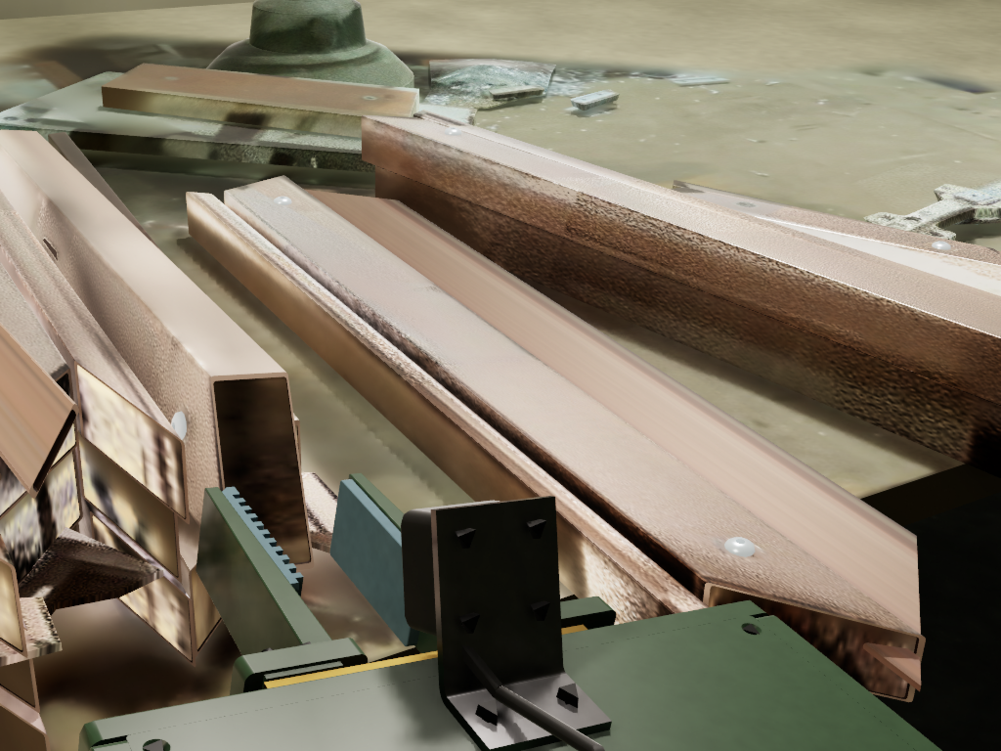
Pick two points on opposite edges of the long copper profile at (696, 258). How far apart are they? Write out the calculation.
True size ≈ 6.2 cm
Endpoints: (664, 336), (719, 205)
Size in the image = √((719 − 664)² + (336 − 205)²) = 142 px
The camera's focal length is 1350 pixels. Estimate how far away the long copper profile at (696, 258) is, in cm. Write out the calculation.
Distance from the camera = focal length × true size / size in the image = 1350 × 6.2 / 142 = 58.9 cm
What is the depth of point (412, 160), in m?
0.65
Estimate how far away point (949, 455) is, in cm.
47.5
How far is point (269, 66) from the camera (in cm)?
84.2
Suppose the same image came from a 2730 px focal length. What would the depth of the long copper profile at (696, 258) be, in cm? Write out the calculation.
Distance from the camera = focal length × true size / size in the image = 2730 × 6.2 / 142 = 119.2 cm
